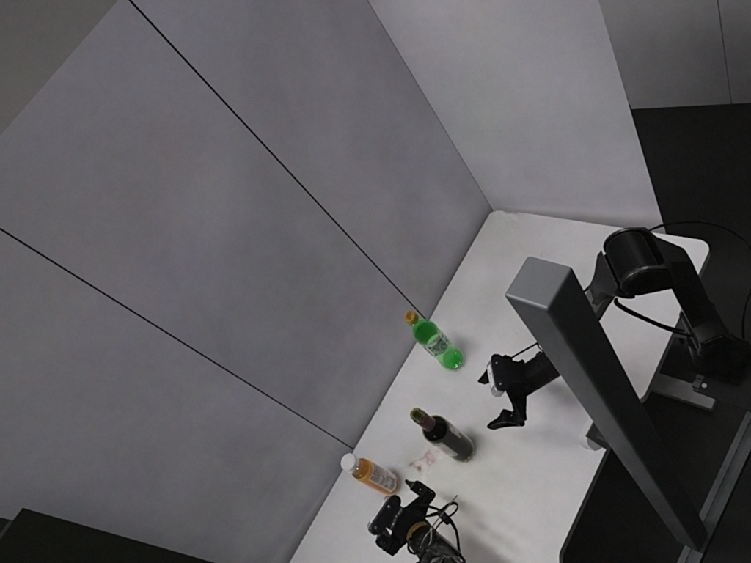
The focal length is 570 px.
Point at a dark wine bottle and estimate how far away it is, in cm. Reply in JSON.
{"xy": [464, 446], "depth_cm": 128.5}
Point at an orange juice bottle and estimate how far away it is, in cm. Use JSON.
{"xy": [367, 467], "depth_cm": 128.7}
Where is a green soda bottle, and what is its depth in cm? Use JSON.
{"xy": [424, 334], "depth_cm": 134.0}
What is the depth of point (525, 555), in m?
1.150
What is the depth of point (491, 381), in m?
1.099
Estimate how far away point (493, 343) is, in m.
1.453
